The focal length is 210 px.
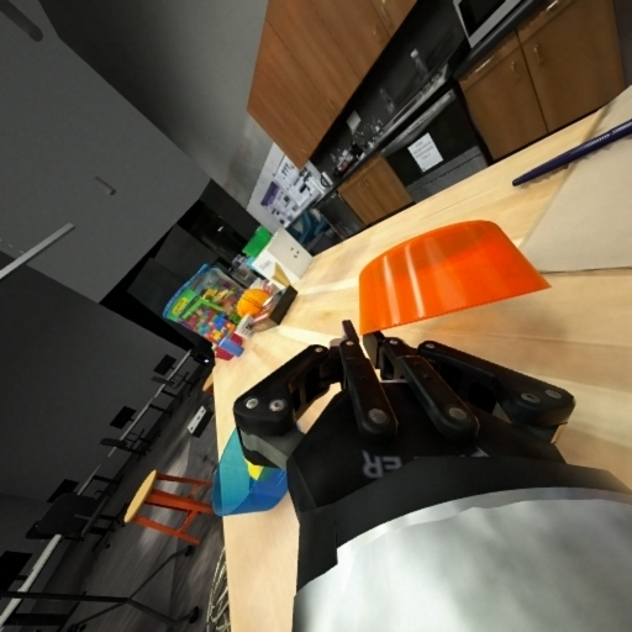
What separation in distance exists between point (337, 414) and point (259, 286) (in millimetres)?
976

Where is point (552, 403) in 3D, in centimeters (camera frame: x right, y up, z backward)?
(8.5, -3.1, -7.7)

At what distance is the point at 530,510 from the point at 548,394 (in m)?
0.081

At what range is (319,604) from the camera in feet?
0.107

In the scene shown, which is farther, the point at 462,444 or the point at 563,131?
the point at 563,131

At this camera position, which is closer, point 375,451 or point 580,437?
point 375,451

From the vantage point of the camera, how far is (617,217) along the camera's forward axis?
0.149 m

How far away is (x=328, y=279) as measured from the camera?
1.730 feet

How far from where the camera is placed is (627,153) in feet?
0.558

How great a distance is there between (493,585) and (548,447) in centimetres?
6.7

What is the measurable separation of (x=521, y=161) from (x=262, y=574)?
521 millimetres

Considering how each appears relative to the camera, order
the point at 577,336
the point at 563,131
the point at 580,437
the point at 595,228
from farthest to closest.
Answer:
the point at 563,131 > the point at 595,228 > the point at 577,336 > the point at 580,437

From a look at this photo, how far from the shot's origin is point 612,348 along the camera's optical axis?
116 mm

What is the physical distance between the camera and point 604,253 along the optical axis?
0.143 metres

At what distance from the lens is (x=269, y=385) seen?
3.53 inches

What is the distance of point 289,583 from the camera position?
16.8 centimetres

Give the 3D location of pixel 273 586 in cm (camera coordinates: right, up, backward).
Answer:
(-3.5, -22.4, -17.6)

